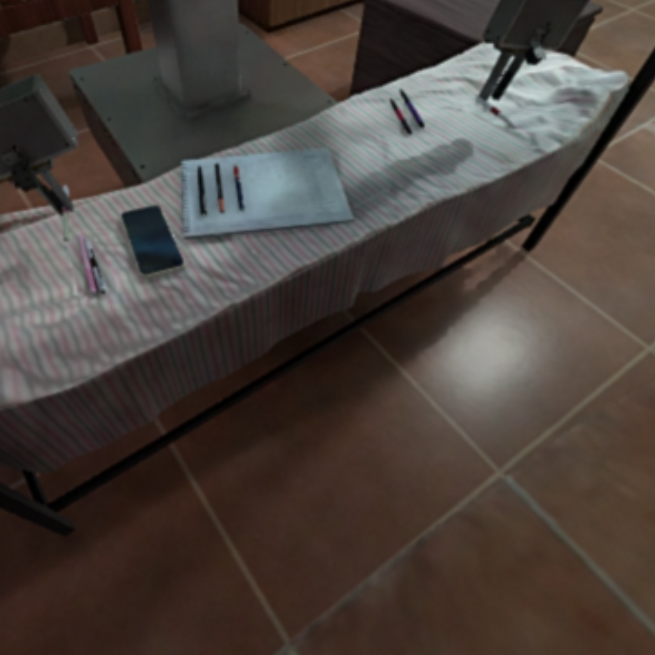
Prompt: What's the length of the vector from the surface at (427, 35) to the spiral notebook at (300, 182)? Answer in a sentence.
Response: They're about 0.93 m apart.

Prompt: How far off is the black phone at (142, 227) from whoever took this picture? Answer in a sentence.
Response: I'd say 0.74 m.

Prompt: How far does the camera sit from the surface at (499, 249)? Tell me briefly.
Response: Approximately 1.51 m.

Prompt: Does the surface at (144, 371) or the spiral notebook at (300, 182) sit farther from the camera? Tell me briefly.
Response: The spiral notebook at (300, 182), I'd say.

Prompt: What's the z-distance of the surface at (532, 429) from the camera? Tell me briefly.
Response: Looks like 1.16 m.

